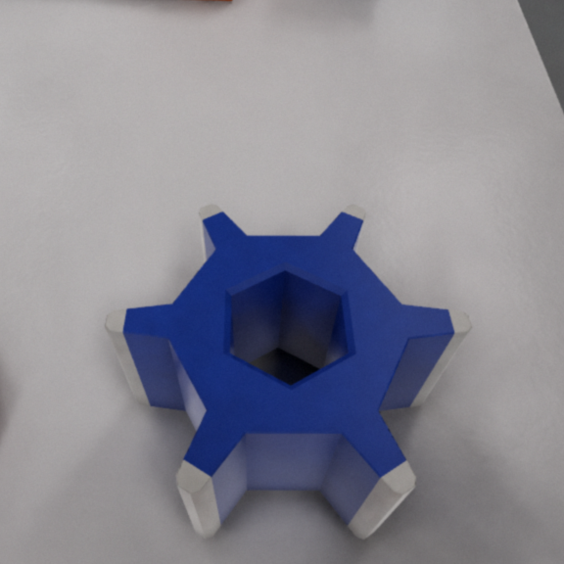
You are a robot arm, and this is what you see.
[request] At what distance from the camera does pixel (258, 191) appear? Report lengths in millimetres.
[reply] About 175 millimetres.
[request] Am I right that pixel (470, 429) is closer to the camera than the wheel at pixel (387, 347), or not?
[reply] no
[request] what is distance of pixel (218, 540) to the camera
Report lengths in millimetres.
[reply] Somewhere near 114 millimetres.
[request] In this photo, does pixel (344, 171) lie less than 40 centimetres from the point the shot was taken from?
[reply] yes
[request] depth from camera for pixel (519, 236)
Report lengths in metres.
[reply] 0.169 metres.
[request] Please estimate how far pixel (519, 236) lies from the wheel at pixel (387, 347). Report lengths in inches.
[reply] Just about 3.6 inches.
